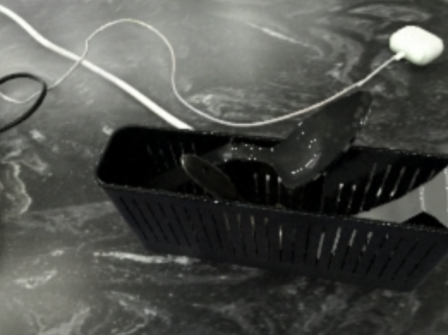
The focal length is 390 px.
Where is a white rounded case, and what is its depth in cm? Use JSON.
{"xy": [417, 42], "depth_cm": 46.9}
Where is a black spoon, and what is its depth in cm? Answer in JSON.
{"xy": [306, 148], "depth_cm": 26.5}
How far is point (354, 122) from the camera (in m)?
0.227
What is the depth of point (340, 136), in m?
0.241
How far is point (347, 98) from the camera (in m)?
0.232
